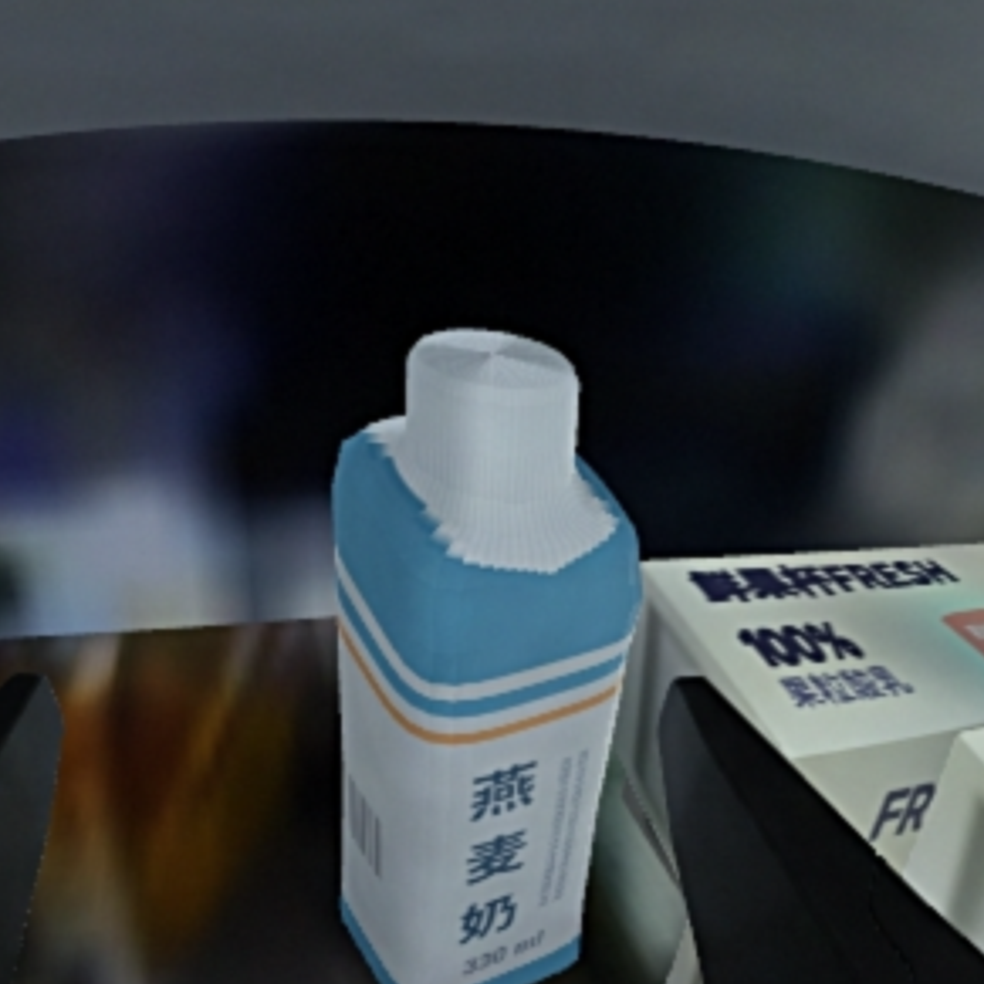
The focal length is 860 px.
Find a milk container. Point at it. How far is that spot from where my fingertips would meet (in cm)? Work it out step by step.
Where the fingertips would meet: at (356, 710), depth: about 10.4 cm
Milk container: at (498, 647), depth: about 14.4 cm
Forward = object depth - fingertip depth = 14.4 - 10.4 = 4.0 cm
Right of the fingertips: about 2.3 cm
Down from the fingertips: about -0.2 cm
Total distance = sqrt(forward^2 + right^2 + down^2) = sqrt(4.0^2 + 2.3^2 + (-0.2)^2) = 4.6 cm
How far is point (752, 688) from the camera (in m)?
0.138
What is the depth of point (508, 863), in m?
0.167
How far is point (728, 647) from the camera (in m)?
0.151
